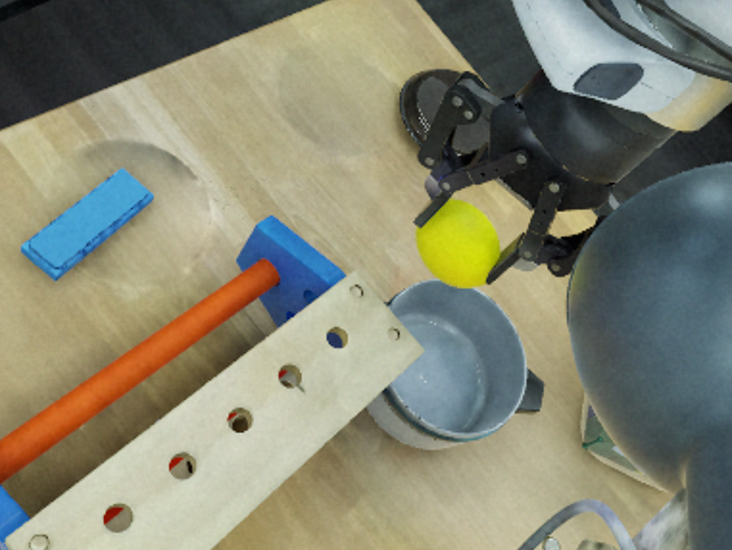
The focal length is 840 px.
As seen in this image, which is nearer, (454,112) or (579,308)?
(579,308)

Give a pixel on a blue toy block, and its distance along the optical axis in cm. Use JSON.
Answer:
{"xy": [108, 200], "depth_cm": 62.4}

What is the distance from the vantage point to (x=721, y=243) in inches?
11.95

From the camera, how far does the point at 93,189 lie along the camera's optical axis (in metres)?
0.639

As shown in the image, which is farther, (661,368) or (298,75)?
(298,75)

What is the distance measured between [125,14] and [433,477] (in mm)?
1304

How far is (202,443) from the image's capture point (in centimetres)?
47.0

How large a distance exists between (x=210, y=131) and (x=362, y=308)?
9.62 inches

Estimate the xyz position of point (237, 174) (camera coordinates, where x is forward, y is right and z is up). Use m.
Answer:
(0.691, -0.104, 0.082)

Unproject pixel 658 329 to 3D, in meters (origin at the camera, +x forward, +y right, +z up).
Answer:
(0.307, 0.109, -0.020)

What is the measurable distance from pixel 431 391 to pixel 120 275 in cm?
25.2

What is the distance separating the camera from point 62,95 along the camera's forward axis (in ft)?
5.001

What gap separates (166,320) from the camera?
618 mm

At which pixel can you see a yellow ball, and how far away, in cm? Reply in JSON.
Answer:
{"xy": [469, 245], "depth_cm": 53.1}

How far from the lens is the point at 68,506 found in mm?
433

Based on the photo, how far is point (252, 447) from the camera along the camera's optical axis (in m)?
0.479

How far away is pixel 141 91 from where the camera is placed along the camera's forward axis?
689mm

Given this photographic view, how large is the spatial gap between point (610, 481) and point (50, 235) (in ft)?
1.576

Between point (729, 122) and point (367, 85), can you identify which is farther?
point (729, 122)
